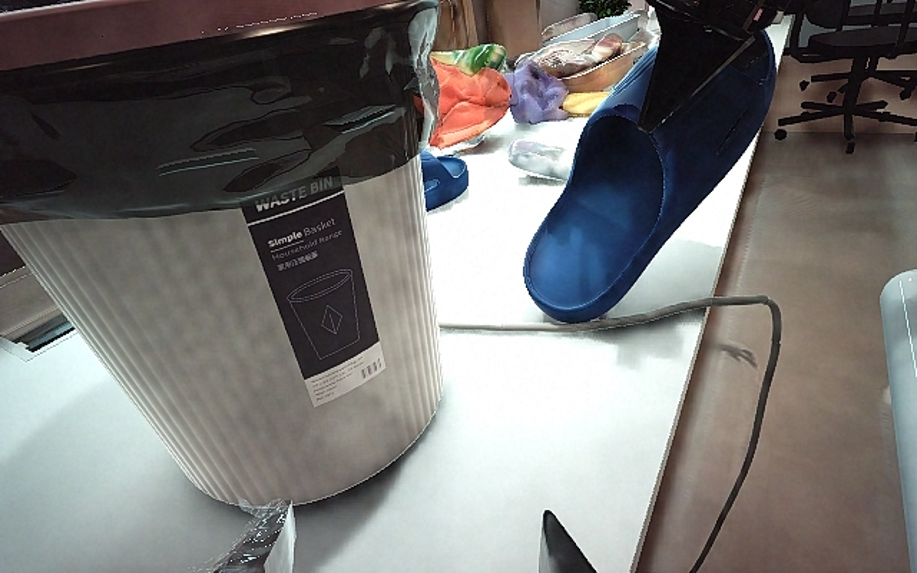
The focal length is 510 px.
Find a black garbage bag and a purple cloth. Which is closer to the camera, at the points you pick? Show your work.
Black garbage bag: at (282, 136), depth ≈ 17.8 cm
Purple cloth: at (536, 85), depth ≈ 94.2 cm
Comparison: 17.8 < 94.2
Closer: black garbage bag
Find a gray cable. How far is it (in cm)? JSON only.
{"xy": [775, 327], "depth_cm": 45.1}
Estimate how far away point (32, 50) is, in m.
0.144
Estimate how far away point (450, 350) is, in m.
0.413
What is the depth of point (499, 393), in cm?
36.4
